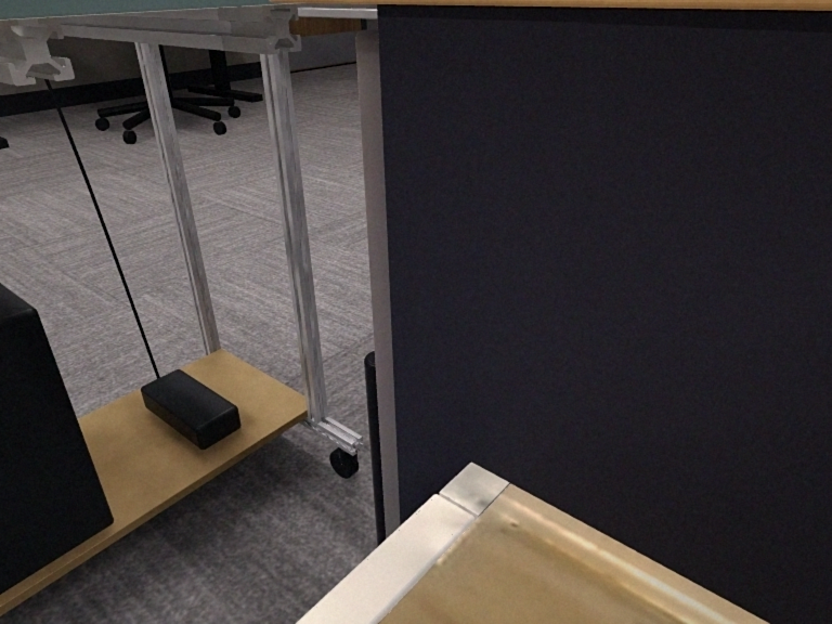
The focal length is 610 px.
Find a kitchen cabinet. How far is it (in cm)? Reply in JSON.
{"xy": [387, 579], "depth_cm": 12.7}
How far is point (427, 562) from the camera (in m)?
0.130
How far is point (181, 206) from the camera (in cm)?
82.6
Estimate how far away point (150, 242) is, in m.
1.576
